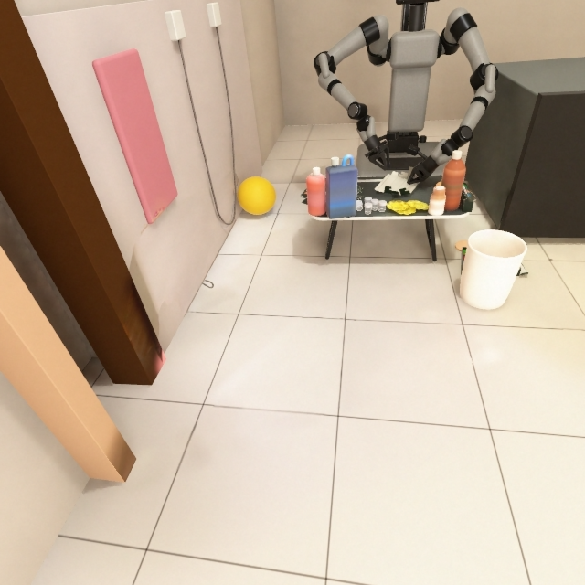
The straight-line distance between the large blue bottle seen at x=346, y=202 and the point at x=570, y=381 is 3 ft.
The point at x=17, y=293 sits 2 ft from the camera.
The extra depth of the yellow ball seen at x=250, y=200 over the large blue bottle seen at x=346, y=202 is 2 ft.
The scene depth at the large reddish-brown paint bottle seen at x=454, y=173 is 4 ft.
From where the picture was taken, the small brown-white bottle seen at x=438, y=195 is about 5 ft away.
In this image, the point at x=239, y=88 is behind the white bucket seen at x=486, y=252 by roughly 2 ft.
By my estimate, the red paint bottle seen at x=319, y=205 is 5 ft from the camera.
